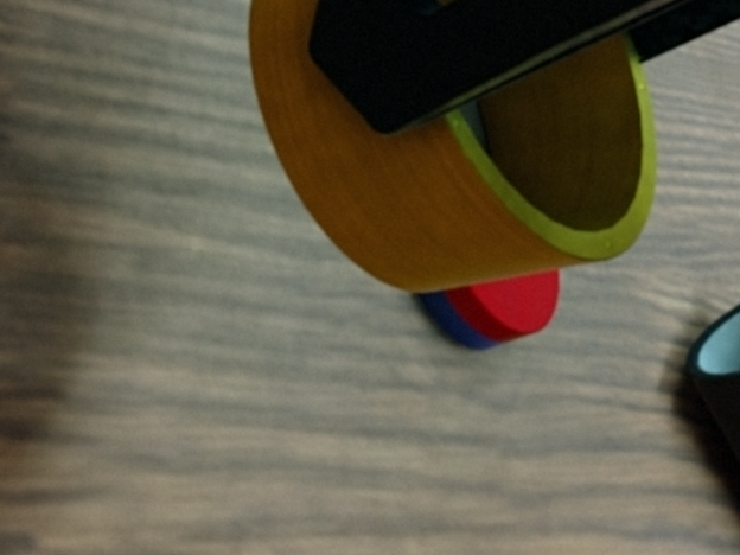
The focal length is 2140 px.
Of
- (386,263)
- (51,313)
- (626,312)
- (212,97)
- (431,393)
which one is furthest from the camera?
(626,312)

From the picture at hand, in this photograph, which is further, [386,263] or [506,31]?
[386,263]

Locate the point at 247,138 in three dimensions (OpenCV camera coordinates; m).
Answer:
(-0.021, -0.024, 0.366)

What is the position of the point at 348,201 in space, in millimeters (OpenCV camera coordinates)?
(-3, -9, 259)

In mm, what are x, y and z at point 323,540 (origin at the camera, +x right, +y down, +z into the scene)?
(-8, 43, 348)

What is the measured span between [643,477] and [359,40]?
0.219 meters

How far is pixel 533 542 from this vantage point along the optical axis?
0.399m

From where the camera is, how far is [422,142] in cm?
24.8

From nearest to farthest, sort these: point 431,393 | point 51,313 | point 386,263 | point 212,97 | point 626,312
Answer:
point 386,263, point 51,313, point 212,97, point 431,393, point 626,312

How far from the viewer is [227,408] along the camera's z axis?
33.9 centimetres

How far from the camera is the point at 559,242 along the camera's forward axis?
0.257 meters

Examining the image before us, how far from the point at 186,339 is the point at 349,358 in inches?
1.68

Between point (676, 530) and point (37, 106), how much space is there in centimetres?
18.4

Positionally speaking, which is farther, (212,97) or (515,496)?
(515,496)

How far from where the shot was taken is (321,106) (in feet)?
0.835

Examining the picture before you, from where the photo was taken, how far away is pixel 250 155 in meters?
0.365

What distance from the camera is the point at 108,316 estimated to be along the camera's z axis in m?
0.322

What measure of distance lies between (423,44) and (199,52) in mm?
133

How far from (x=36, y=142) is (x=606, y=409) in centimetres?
15.9

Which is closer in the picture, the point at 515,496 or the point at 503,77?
the point at 503,77

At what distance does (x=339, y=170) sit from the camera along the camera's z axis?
256mm

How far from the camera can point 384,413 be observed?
37.4 cm
